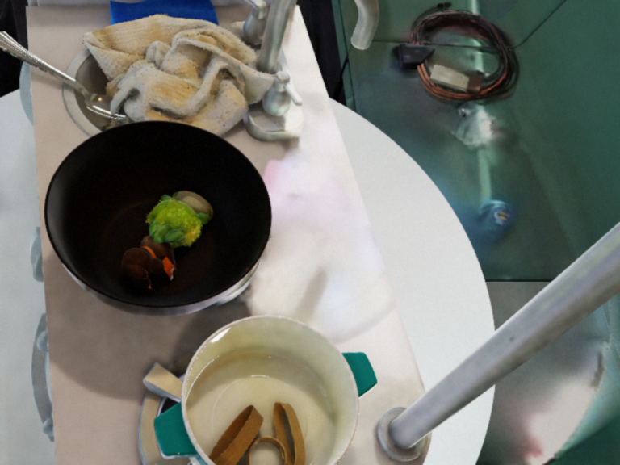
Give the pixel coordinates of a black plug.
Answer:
[416,53]

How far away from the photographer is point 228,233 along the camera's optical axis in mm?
602

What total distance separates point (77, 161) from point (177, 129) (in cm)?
8.5

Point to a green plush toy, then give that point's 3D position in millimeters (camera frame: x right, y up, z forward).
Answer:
[192,213], at (-98, 16, 584)

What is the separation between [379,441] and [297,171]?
27.4 centimetres

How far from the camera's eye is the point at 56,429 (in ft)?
1.716

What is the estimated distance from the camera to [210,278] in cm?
58.0

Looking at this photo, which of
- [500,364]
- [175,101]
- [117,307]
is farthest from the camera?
[175,101]

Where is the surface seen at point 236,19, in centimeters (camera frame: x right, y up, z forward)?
(-8.3, 24.1, 79.2)

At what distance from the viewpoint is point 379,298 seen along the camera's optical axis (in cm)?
64.0

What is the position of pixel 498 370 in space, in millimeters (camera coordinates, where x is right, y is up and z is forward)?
(114, -84, 423)

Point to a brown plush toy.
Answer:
(136, 259)

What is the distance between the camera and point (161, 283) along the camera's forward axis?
0.570 m

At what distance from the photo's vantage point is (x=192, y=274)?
58.0 centimetres

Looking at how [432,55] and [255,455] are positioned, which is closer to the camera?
[255,455]

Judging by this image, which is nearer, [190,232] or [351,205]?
[190,232]

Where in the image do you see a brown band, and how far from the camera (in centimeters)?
(228, 449), 48.7 centimeters

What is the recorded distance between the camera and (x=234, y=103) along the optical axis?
67.8 cm

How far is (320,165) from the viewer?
70.7cm

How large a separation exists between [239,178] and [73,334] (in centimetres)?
18.6

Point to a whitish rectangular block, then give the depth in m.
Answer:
(439, 74), 1.890 m

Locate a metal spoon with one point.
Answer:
(90, 102)

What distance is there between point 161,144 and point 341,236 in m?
0.189
